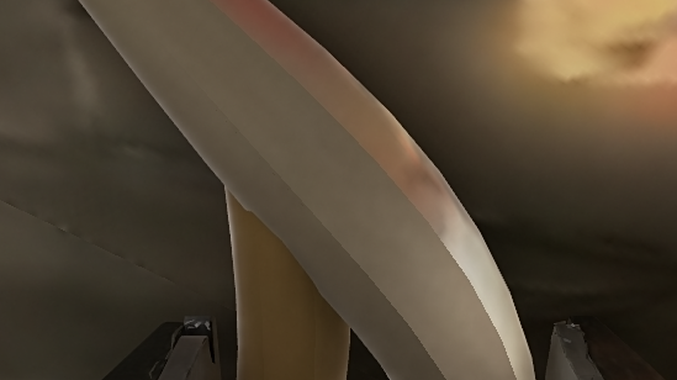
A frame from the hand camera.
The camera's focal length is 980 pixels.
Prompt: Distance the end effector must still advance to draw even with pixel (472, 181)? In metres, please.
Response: 0.009 m

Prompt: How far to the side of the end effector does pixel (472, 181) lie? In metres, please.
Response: right: 0.009 m

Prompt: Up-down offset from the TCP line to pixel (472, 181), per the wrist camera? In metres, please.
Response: up: 0.017 m

